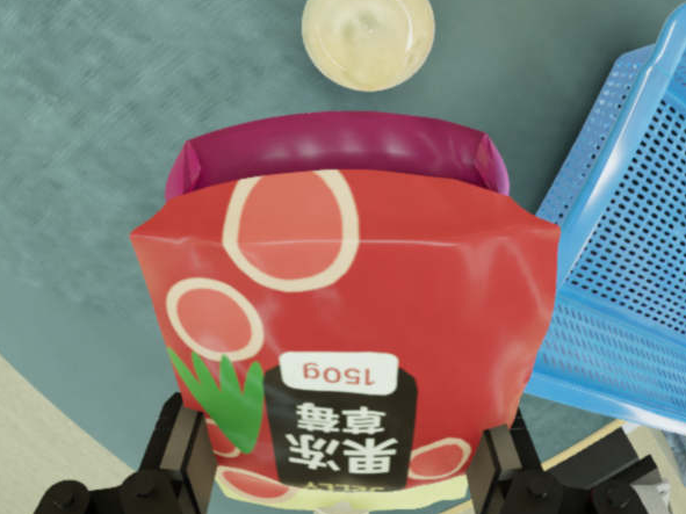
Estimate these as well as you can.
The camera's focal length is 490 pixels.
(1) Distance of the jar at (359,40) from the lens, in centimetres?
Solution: The jar at (359,40) lies at roughly 21.7 centimetres from the camera.
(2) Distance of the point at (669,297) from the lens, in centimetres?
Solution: The point at (669,297) lies at roughly 38.7 centimetres from the camera.
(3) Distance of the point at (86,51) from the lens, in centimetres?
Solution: The point at (86,51) lies at roughly 29.8 centimetres from the camera.
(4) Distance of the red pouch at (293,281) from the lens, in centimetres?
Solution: The red pouch at (293,281) lies at roughly 8.9 centimetres from the camera.
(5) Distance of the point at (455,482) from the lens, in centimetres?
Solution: The point at (455,482) lies at roughly 14.1 centimetres from the camera.
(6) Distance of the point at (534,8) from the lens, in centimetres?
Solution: The point at (534,8) lies at roughly 29.0 centimetres from the camera.
